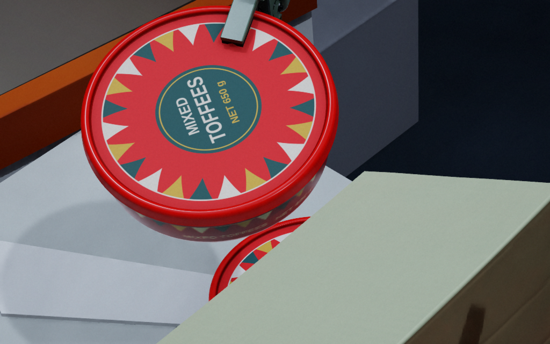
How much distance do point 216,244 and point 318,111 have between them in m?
0.46

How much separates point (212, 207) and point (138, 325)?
1.361ft

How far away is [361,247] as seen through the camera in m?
1.09

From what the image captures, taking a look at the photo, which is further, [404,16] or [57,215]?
[404,16]

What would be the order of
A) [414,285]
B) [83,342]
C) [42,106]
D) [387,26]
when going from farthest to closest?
[387,26], [42,106], [83,342], [414,285]

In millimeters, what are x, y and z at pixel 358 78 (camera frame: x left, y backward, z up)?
(-168, -2768, 187)

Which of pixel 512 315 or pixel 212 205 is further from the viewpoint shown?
pixel 212 205

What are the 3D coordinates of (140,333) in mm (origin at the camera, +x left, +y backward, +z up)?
(156, -1595, -187)

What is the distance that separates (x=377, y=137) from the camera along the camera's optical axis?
2.92 metres

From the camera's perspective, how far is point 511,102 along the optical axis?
304.5 centimetres

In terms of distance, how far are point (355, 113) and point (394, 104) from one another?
5.18 inches

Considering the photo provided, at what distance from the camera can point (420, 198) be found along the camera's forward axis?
112.5cm

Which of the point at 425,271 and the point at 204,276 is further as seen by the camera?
the point at 204,276

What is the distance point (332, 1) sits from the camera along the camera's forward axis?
274.8cm

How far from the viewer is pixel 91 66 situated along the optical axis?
1860 millimetres

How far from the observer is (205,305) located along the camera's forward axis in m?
1.12

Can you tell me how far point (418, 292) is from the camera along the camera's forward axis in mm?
986

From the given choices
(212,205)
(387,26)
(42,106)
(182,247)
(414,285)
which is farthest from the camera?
(387,26)

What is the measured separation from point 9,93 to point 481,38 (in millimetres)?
1638

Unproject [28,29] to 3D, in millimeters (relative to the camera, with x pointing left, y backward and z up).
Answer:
(346, -1937, 200)

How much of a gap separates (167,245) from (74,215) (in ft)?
0.45

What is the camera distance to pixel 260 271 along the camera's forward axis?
3.711ft

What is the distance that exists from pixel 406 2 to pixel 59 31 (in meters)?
1.03
